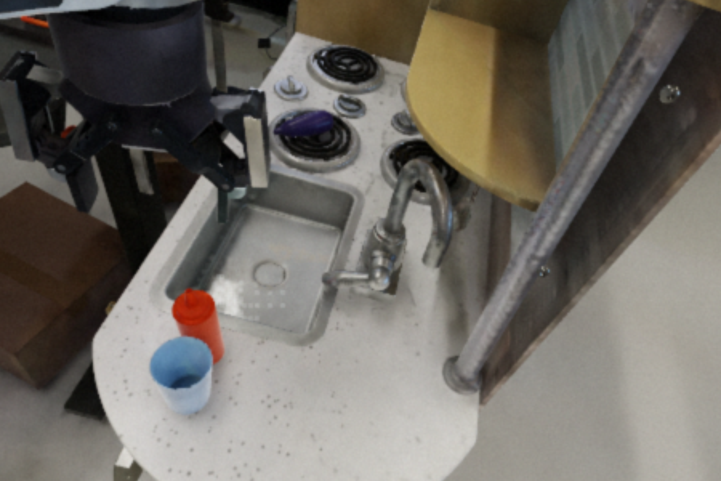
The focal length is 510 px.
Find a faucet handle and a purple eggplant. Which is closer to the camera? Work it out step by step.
Faucet handle: at (375, 281), depth ≈ 54.2 cm
Purple eggplant: at (310, 121), depth ≈ 69.8 cm
Comparison: 54.2 < 69.8
Closer to the camera: faucet handle
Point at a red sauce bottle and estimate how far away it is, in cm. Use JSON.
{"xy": [202, 323], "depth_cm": 43.0}
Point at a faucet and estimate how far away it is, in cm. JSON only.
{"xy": [399, 210], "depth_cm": 52.5}
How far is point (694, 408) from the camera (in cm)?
126.7
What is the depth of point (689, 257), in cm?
163.5
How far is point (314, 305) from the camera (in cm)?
64.4
